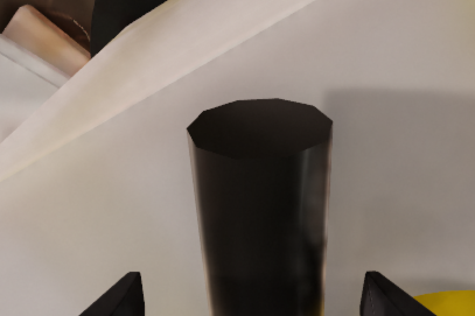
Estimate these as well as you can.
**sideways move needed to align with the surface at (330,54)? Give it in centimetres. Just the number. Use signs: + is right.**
+2

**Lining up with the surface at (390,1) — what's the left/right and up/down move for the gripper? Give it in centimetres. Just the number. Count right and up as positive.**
[+3, +7]

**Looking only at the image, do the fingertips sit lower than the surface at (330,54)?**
yes

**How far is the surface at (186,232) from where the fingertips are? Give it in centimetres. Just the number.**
3

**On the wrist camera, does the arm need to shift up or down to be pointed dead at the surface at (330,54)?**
up

